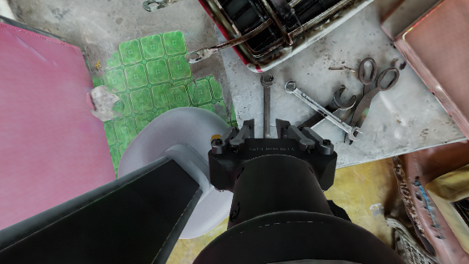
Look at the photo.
Q: What translation, sideways and vertical only, points the jaws at the scissors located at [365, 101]? (Unit: centimeters)
A: right 15.8, up 1.9
Q: What translation, sideways and vertical only, points the jaws at the silver combination wrench located at [319, 109]? (Unit: centimeters)
A: right 8.5, up 0.7
Q: What translation, sideways and vertical only, points the jaws at the grey open end wrench located at [268, 83]? (Unit: centimeters)
A: right 0.7, up 4.5
Q: What translation, sideways and vertical only, points the jaws at the surface at [261, 68]? (Unit: centimeters)
A: left 0.5, up 6.8
Q: What translation, sideways and vertical only, points the jaws at the surface at [439, 12]? (Unit: centimeters)
A: right 26.8, up 15.2
Q: If the hand keeps moving straight where it points, how far until the fingertips are level with the scissors? (Unit: centimeters) Digits only.
A: 3.3
Q: Along the approach vector, what's the offset from the TCP to the silver combination wrench located at [319, 109]? (Unit: centimeters) Digits only.
A: 2.6
Q: What forward distance along the tool axis separates the fingertips from the grey open end wrench located at [268, 83]? (Unit: centimeters) Digits only.
A: 3.9
